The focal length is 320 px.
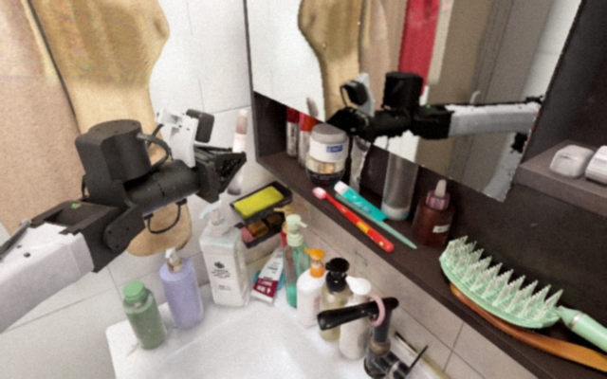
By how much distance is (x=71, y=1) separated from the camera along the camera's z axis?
42.3cm

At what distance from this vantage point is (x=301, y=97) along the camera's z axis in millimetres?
502

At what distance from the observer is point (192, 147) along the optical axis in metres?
0.442

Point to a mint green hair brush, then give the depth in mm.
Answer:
(515, 312), 341 mm

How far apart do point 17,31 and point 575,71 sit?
599 mm

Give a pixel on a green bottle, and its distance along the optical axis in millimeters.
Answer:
[151,329], 671 millimeters

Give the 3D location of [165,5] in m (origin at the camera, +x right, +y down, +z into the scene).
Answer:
(-0.227, -0.304, 0.535)

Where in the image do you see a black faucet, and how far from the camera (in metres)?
(382, 353), 0.607 metres

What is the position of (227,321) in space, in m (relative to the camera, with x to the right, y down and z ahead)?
(-0.180, 0.313, 0.768)

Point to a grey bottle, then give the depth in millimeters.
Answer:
(398, 210), 501 millimeters

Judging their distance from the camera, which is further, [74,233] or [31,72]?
[31,72]

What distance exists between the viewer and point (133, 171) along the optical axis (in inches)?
15.50

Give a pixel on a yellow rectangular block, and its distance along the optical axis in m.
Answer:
(266, 201), 0.754 m

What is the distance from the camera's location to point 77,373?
735 mm

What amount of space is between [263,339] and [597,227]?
28.25 inches

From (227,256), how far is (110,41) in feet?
1.439

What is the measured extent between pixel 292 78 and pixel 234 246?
36.9cm

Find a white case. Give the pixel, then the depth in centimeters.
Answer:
[567, 167], 25.5 centimeters

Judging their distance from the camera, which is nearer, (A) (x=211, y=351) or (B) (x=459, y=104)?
(B) (x=459, y=104)

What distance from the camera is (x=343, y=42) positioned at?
395 mm

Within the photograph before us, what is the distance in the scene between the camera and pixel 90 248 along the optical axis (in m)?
0.339

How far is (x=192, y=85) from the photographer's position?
2.014 ft

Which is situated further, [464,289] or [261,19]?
[261,19]
